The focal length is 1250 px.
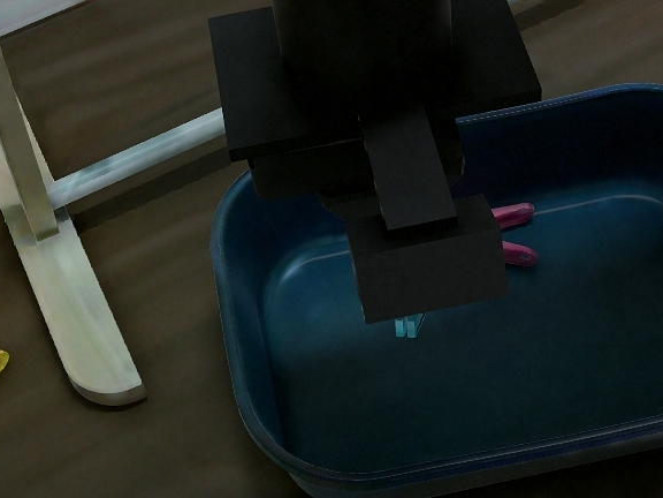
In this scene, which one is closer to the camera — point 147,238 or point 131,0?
point 147,238

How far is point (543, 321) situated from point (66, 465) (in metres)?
0.227

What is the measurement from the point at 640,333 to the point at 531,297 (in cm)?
5.2

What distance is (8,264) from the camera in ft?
2.049

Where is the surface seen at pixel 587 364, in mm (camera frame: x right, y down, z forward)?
(116, 52, 565)

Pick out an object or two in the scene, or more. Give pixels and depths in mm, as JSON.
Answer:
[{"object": "pink clothespin", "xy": [504, 213], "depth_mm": 599}, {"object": "wooden clothesline stand", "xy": [84, 325], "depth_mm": 585}]

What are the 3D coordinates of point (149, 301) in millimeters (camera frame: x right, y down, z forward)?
(-88, 25, 606)

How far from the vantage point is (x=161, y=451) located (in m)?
0.561

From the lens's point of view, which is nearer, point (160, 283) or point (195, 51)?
point (160, 283)

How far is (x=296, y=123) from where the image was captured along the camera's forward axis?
1.320 feet

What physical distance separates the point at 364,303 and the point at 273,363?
0.734 ft

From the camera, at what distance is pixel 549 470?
530mm

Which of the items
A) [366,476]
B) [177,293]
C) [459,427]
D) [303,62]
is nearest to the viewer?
[303,62]

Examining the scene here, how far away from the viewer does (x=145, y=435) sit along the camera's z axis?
566 millimetres

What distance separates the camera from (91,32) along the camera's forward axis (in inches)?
27.97

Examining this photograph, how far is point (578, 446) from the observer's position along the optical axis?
18.94 inches

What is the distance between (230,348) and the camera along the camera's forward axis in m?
0.513

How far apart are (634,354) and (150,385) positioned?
0.222 metres
